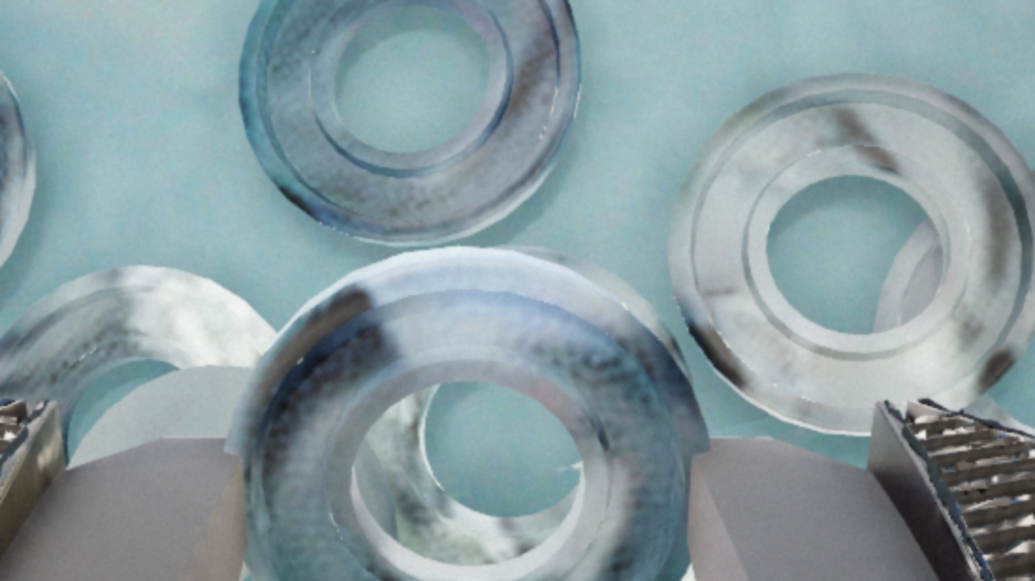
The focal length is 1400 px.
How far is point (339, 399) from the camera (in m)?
0.14
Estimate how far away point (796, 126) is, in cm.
18.5
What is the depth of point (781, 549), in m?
0.11
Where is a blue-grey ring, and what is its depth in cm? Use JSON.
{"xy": [659, 427], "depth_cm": 13.7}
